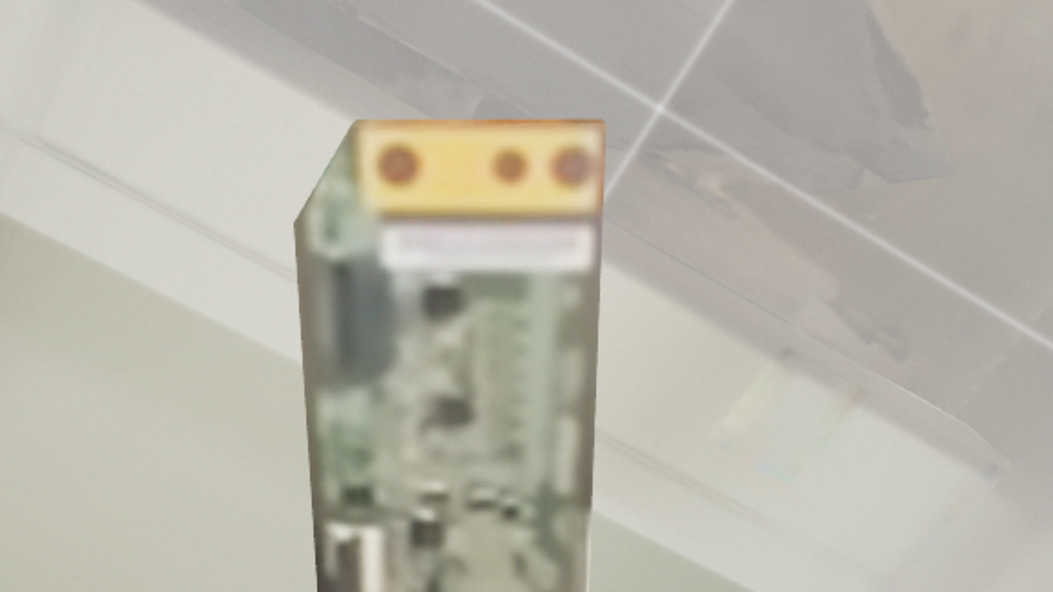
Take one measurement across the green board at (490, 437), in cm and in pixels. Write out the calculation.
Actual size: about 3.9 cm
Opposite edges: (308, 437), (594, 437)
Size in pixels = 594 - 308 = 286 px
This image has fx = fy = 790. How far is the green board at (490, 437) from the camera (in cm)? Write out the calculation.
Distance from the camera = focal length * actual size / size in pixels = 790 * 3.9 / 286 = 10.8 cm
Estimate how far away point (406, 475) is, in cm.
11.0
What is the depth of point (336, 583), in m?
0.115
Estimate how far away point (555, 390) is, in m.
0.106
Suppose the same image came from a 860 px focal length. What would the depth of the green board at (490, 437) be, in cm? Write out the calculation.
Distance from the camera = focal length * actual size / size in pixels = 860 * 3.9 / 286 = 11.7 cm
